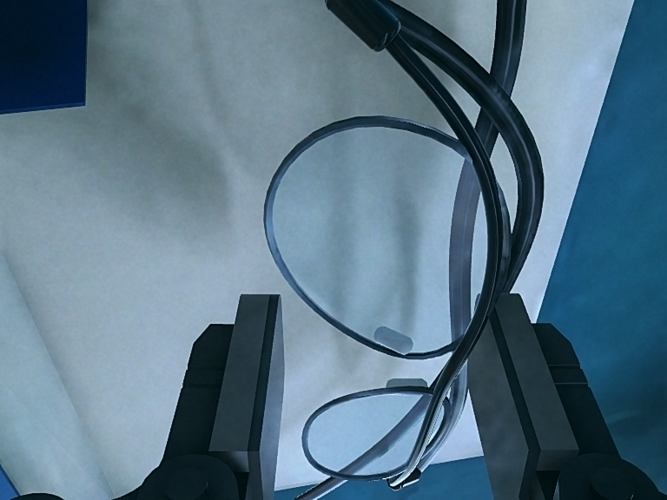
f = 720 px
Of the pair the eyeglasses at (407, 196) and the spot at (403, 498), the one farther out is the spot at (403, 498).
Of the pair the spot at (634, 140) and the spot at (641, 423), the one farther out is the spot at (641, 423).
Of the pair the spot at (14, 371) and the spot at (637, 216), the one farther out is the spot at (637, 216).
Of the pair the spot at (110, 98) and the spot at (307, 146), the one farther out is the spot at (110, 98).
